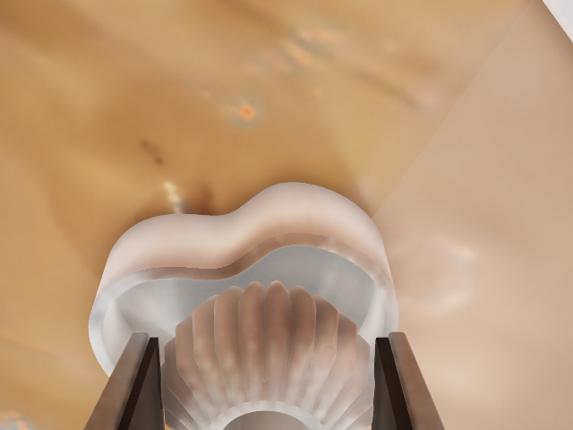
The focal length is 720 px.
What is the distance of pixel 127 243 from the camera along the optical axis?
7.39 inches

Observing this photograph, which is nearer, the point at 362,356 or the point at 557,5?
the point at 557,5

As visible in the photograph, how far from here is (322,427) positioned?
0.16 m

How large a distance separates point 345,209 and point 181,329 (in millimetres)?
51

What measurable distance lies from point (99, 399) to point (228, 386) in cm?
2.8

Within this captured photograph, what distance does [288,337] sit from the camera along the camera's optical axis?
0.527ft

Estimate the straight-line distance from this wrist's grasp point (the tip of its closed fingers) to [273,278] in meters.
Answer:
0.03

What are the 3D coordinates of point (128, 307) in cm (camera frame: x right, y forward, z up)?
(-4.4, 20.0, -2.6)

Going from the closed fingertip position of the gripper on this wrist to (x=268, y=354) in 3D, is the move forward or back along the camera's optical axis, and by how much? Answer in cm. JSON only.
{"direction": "back", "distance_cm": 1.9}

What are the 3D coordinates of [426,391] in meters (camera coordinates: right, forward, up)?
(0.029, 0.150, -0.037)

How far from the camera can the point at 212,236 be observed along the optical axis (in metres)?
0.18

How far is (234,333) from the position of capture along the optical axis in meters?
0.16

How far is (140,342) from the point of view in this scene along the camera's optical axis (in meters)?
0.17

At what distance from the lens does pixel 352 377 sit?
16.6 cm

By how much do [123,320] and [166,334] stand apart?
1.3 cm

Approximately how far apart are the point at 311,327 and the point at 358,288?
0.124 ft

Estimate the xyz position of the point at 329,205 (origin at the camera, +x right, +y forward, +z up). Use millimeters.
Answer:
(11, 181, 2)

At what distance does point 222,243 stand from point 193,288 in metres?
0.02

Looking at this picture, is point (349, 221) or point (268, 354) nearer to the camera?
point (268, 354)

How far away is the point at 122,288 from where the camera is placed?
0.17 metres

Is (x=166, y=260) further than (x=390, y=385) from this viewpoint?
Yes

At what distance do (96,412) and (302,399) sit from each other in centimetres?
4.4

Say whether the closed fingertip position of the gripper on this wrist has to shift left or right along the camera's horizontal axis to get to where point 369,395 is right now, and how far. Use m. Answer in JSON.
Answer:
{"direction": "right", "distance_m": 0.024}

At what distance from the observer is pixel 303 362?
15.9cm

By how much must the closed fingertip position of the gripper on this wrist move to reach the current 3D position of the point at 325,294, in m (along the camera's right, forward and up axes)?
(0.015, 0.020, 0.020)
